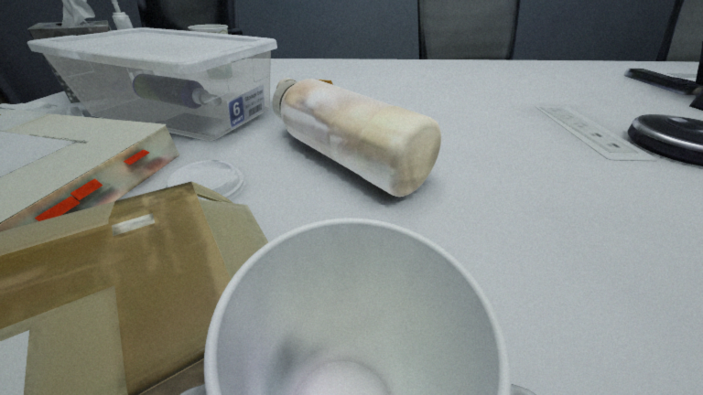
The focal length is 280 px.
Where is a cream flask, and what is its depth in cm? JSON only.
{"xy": [365, 132], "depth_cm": 28.8}
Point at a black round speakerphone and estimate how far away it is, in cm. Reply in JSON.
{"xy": [663, 134], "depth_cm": 40.0}
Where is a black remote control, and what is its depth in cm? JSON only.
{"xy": [644, 77], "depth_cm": 72.6}
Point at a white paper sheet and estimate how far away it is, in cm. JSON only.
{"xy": [22, 150], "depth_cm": 30.8}
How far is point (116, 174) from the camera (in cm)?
30.8
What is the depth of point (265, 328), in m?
0.114
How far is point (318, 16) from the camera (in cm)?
169.4
